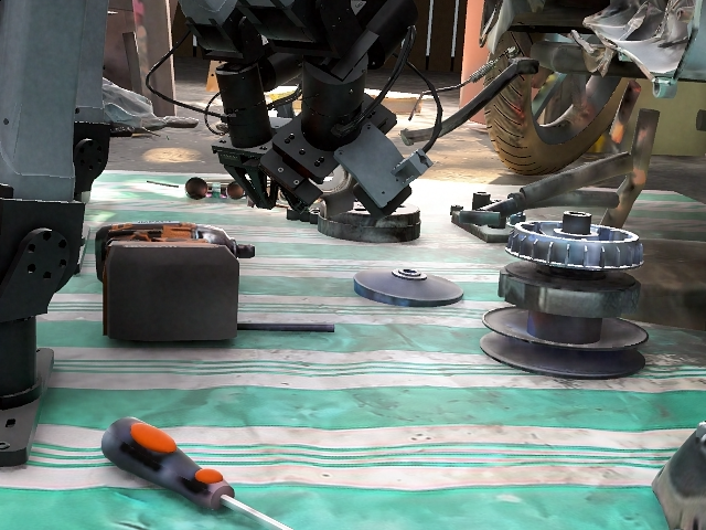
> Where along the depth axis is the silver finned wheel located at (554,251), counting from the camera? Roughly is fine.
I'd estimate 33 inches.
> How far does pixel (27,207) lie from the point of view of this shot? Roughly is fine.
Pixel (27,207) sits about 27 inches away.
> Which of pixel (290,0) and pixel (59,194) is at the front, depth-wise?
Pixel (59,194).
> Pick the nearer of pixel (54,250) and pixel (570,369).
The nearer one is pixel (54,250).
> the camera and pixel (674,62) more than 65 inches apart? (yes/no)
No
